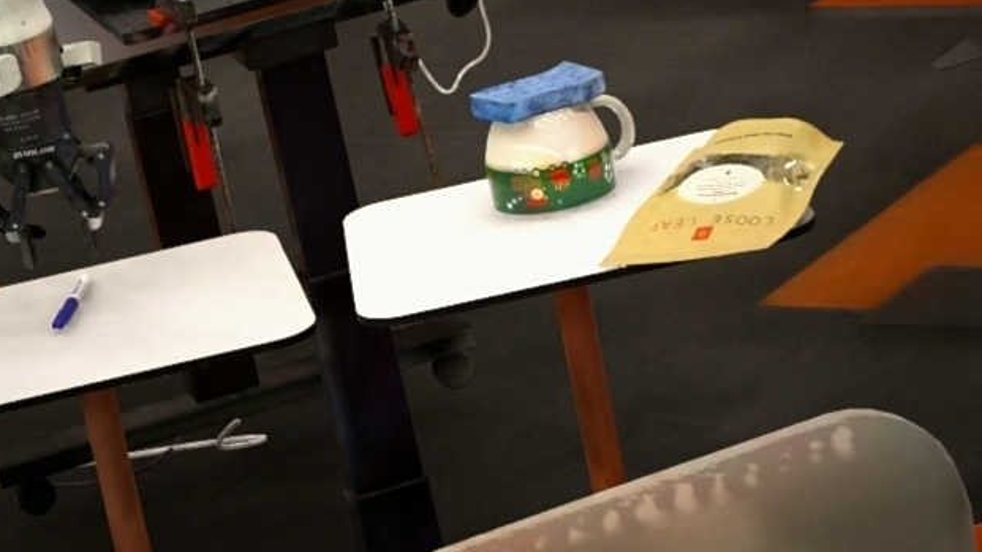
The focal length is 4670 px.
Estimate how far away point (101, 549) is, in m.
5.56
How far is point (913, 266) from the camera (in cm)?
595.6
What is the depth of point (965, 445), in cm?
532.1
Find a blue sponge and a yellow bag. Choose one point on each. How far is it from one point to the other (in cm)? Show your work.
Blue sponge: pixel (516, 95), depth: about 433.7 cm
Yellow bag: pixel (698, 212), depth: about 419.7 cm
Gap across the image: about 19.1 cm
Depth gap = 433.7 - 419.7 = 14.0 cm
Total distance = sqrt(gap across the image^2 + depth gap^2) = sqrt(19.1^2 + 14.0^2) = 23.7 cm
